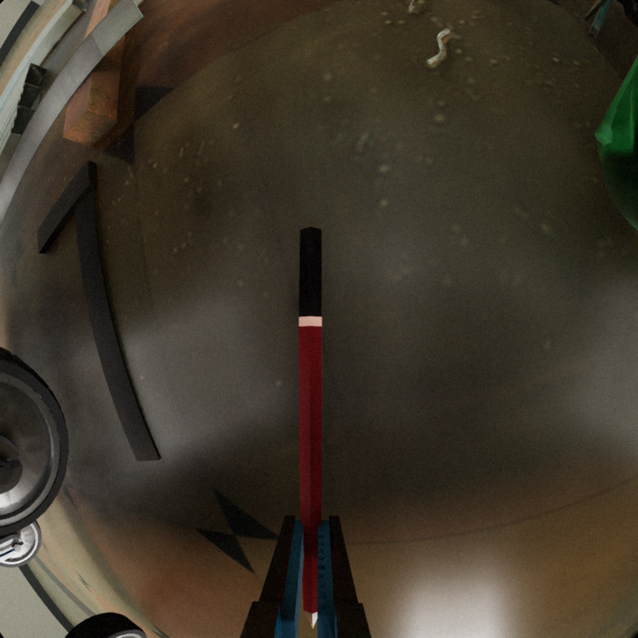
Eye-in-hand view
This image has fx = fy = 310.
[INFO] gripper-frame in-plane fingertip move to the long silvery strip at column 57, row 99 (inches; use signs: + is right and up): -9.5, 11.3
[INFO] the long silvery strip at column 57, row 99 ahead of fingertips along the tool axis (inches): 1.7
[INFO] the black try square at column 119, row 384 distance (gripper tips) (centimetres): 16.9
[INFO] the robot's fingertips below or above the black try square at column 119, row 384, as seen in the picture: below
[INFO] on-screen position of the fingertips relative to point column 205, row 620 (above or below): above
